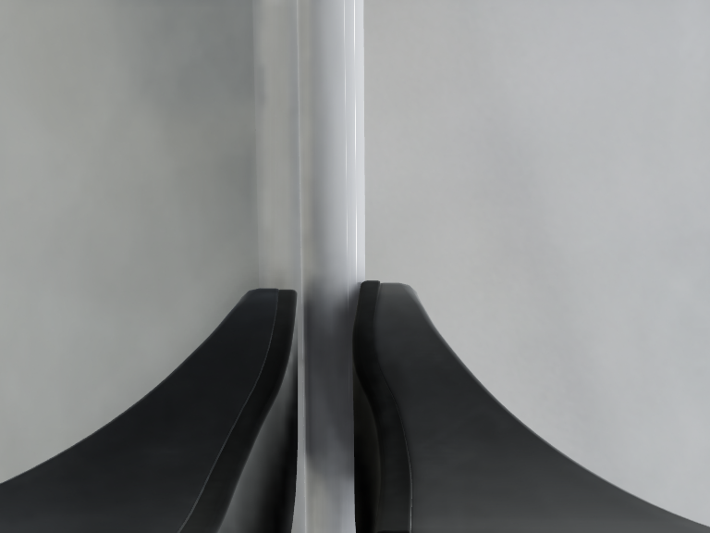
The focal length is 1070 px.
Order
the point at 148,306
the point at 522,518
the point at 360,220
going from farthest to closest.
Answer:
the point at 148,306, the point at 360,220, the point at 522,518

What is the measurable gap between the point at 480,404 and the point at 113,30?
8.8cm

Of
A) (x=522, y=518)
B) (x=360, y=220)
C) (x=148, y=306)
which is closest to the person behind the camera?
(x=522, y=518)

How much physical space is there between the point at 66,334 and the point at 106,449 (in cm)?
8.7

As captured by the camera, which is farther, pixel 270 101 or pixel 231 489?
pixel 270 101

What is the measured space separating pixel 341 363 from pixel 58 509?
0.059 metres

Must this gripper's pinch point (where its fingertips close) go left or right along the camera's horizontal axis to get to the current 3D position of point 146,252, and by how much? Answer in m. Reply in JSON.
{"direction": "left", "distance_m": 0.027}

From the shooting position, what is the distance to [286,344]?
10.7 cm

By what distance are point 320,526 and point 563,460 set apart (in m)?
0.057

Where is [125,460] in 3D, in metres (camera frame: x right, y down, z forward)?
(-0.017, 0.015, 0.082)

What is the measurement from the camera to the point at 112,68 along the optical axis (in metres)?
0.154

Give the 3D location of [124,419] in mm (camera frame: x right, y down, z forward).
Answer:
(-19, 13, 90)

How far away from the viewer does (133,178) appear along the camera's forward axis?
0.155 m

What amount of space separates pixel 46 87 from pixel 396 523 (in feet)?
0.378

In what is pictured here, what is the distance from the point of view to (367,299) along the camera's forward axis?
0.117 metres

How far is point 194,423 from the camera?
89mm

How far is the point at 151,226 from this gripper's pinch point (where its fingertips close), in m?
0.039

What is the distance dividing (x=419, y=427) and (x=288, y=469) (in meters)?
0.031

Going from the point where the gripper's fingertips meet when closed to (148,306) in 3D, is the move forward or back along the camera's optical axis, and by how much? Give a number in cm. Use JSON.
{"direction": "forward", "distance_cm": 2.7}

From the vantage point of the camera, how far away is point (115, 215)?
158 millimetres

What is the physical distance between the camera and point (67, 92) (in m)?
0.159

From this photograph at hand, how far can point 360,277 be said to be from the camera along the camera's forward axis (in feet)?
0.411

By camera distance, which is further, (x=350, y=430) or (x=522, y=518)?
(x=350, y=430)

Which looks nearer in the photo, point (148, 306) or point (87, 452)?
point (87, 452)

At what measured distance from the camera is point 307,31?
12.2cm

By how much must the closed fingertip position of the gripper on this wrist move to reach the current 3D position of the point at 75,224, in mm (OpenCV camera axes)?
(-39, -17, 32)

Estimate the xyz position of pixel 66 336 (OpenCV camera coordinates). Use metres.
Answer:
(-0.045, 0.011, 0.167)
